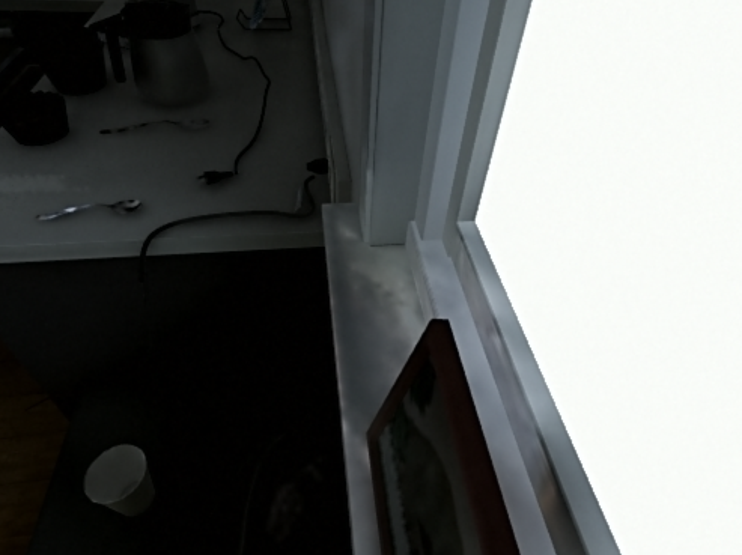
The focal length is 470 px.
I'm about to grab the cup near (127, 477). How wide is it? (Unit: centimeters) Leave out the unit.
11.9
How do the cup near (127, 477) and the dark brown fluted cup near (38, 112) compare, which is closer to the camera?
cup
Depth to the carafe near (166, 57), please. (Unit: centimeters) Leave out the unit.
97.4
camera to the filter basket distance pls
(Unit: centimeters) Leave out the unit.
100.2
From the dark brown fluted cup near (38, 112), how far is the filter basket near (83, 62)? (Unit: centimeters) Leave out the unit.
14.5
